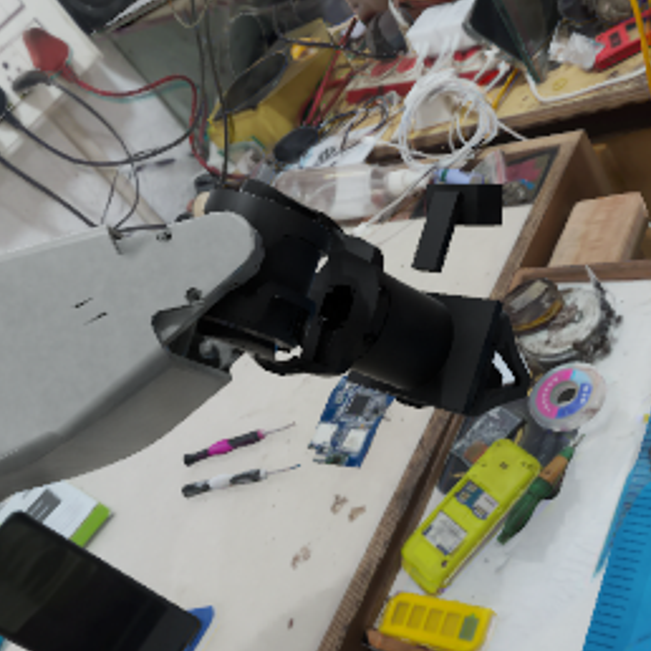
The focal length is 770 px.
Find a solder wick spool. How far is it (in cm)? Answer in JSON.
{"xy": [546, 410], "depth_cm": 55.7}
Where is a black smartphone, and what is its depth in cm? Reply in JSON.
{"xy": [127, 647], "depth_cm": 58.4}
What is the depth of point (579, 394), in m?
0.549
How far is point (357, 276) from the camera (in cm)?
40.6
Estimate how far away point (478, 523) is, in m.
0.524
